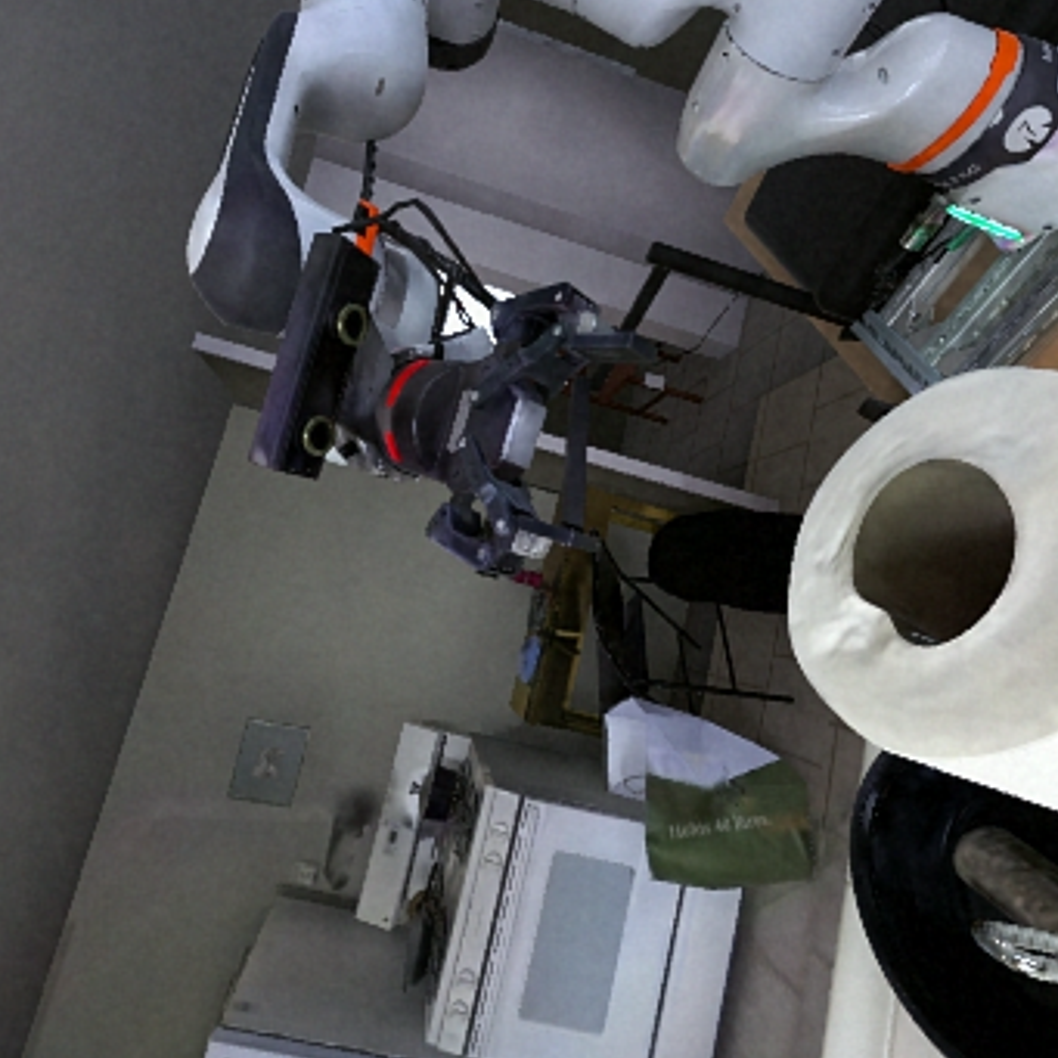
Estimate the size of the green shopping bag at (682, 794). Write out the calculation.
Actual span: about 58.7 cm
Opposite edges: (615, 794), (806, 794)
Span in pixels = 806 - 615 = 191 px
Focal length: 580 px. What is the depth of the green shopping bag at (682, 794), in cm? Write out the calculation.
Distance = focal length * actual span / span in pixels = 580 * 58.7 / 191 = 178.3 cm
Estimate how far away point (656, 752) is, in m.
1.721
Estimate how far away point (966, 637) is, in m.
0.110
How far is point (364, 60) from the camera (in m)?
0.449
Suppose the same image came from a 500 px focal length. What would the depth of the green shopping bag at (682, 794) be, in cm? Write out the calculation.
Distance = focal length * actual span / span in pixels = 500 * 58.7 / 191 = 153.7 cm
